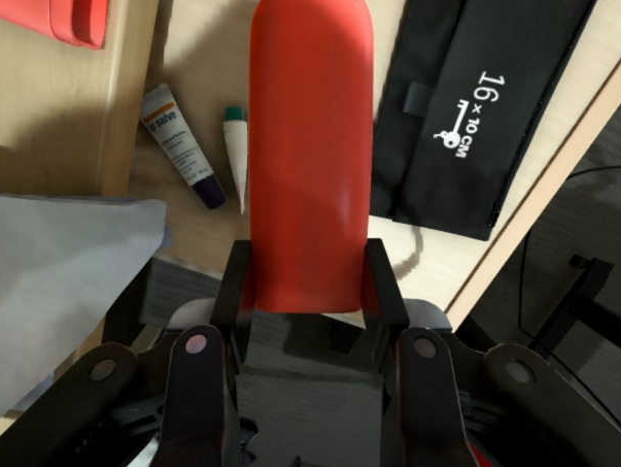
If I'm looking through this camera, how far away is the black pouch near (488, 100)? Give it in cm.
The black pouch near (488, 100) sits about 17.8 cm away.
How much distance separates the camera from the small tube near (160, 117)? Give it in cm.
Looks like 16.9 cm.
Out of point (587, 244) and point (587, 347), which is closer in?
The closer one is point (587, 244).
Camera distance of point (536, 230)? Give it in cm.
100.8 cm or so.
Could you check if point (34, 234) is closer to the camera than 20 cm?
yes
Check the photo: how much farther is point (598, 307) than point (107, 449)? Give it in cm.
Depth difference is 88.7 cm.
what is distance of point (329, 341) to the camera
Give it in cm.
Point (329, 341) sits about 114.4 cm away.
how far between the small tube near (160, 117) and point (587, 347)
Give it in cm.
Best guess: 175.4 cm.
